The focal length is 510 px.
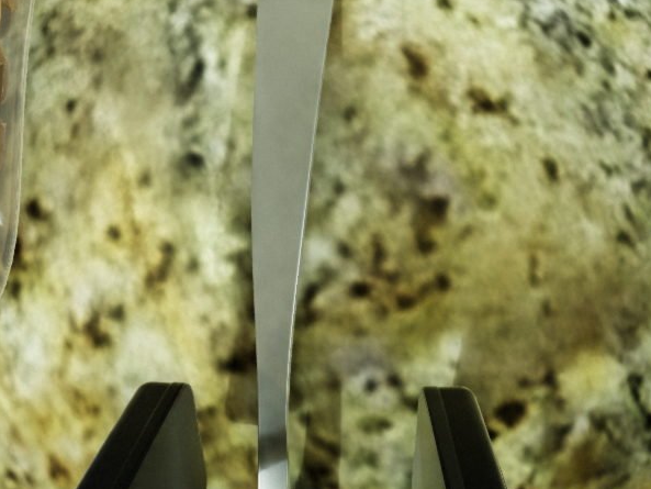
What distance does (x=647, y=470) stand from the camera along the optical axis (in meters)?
0.080

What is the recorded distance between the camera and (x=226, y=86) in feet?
0.298

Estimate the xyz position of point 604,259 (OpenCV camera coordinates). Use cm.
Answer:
(5.2, 0.2, 8.4)

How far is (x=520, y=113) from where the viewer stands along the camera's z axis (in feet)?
0.288

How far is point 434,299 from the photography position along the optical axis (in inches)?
3.36

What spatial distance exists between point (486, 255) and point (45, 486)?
3.88 inches

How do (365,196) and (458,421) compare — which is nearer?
(458,421)

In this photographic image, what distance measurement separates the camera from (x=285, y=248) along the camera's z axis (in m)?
0.077

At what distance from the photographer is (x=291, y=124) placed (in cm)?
8.2

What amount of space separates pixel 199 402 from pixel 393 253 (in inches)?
1.71

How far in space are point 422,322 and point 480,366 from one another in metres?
0.013

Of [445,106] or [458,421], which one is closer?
[458,421]

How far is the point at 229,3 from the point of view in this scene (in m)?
0.093

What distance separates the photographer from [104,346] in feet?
0.286

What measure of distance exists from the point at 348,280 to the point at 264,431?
0.029 meters

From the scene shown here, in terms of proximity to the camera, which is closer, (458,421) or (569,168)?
(458,421)

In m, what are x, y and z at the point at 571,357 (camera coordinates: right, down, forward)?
(0.045, 0.020, 0.083)

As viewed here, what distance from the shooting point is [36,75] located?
9.4 centimetres

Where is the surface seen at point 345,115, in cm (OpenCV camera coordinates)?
(0.3, -2.3, 8.9)

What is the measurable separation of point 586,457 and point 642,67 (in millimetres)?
81

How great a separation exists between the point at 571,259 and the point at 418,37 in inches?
1.99
